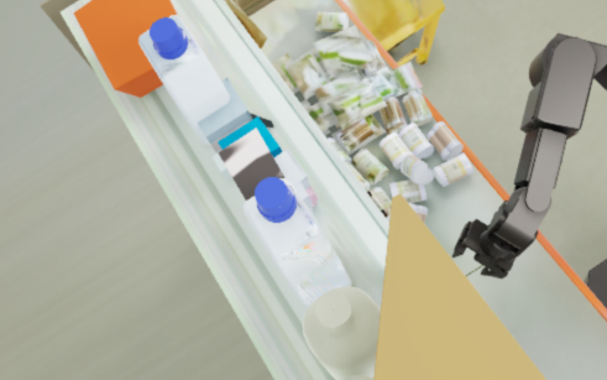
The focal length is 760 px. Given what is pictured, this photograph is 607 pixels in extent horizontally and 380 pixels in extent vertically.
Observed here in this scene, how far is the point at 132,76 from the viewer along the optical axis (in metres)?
1.482

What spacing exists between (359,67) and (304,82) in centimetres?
13.7

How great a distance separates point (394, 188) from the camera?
1728 mm

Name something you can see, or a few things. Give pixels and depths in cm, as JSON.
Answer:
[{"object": "white jug", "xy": [165, 51], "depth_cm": 131.2}, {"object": "yellow label swab tub", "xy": [444, 175], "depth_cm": 172.1}]

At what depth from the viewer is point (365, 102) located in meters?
1.774

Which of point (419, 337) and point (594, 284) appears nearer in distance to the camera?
point (419, 337)

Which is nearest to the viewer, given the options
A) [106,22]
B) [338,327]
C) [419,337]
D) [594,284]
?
[419,337]

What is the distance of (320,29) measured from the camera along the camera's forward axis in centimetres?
195.8

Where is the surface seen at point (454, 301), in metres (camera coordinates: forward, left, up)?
(0.923, -0.181, -0.134)

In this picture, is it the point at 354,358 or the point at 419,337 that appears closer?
the point at 419,337

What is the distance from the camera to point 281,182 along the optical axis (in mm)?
1132

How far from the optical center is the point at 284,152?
133.7 cm

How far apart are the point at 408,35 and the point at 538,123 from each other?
1405 millimetres

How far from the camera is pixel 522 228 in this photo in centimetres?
138.0

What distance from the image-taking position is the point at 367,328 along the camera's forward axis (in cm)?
108.7

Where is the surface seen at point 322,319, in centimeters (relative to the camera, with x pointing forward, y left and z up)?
(104.0, -2.5, -17.8)

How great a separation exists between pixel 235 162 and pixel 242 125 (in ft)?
0.357

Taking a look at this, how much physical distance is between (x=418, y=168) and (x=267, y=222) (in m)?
0.612
